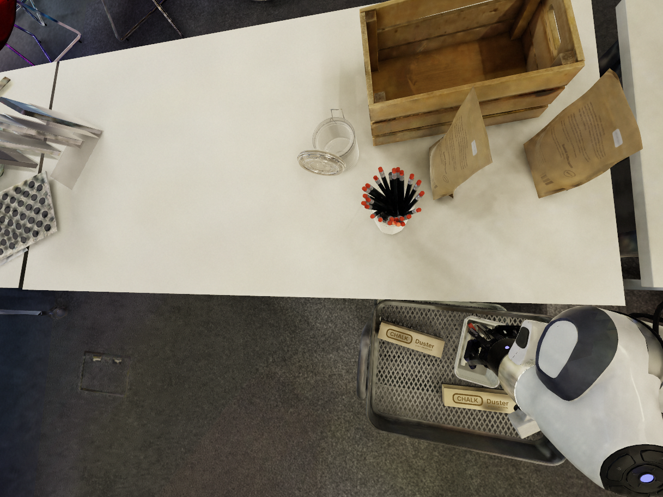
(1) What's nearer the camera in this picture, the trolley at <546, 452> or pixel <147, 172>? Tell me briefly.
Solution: The closer one is the trolley at <546, 452>.
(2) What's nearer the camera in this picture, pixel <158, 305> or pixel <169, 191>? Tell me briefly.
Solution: The closer one is pixel <169, 191>.
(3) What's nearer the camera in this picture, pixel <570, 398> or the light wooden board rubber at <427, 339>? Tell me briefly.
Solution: The closer one is pixel <570, 398>.
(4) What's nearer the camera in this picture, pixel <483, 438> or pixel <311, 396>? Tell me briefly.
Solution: The closer one is pixel <483, 438>.
